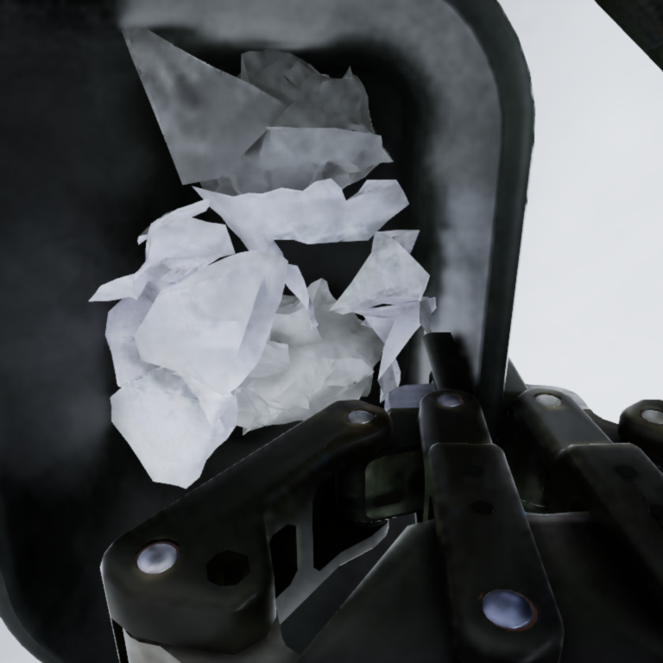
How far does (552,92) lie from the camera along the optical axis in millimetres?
296

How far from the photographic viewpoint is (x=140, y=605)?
80mm

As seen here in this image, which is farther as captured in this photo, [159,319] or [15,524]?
[159,319]

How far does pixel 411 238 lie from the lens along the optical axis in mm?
207

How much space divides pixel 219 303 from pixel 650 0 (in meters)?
1.117

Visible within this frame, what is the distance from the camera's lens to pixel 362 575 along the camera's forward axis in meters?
0.212

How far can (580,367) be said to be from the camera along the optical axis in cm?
35.0

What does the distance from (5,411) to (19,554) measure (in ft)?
0.135

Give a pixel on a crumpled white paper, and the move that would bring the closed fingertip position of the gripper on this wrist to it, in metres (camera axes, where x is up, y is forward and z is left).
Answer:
(293,211), offset (0.049, 0.042, 0.046)

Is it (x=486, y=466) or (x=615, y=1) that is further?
(x=615, y=1)

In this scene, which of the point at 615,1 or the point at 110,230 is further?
the point at 615,1

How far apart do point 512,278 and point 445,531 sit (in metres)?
0.056

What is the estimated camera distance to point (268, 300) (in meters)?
0.199

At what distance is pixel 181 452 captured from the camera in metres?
0.219

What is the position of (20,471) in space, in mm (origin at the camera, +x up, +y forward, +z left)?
(-38, 171, 85)

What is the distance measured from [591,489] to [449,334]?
7.4 cm

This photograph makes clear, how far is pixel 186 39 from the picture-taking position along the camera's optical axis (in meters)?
0.209

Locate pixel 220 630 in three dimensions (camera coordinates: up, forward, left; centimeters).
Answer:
(-3.7, 7.9, 1.4)
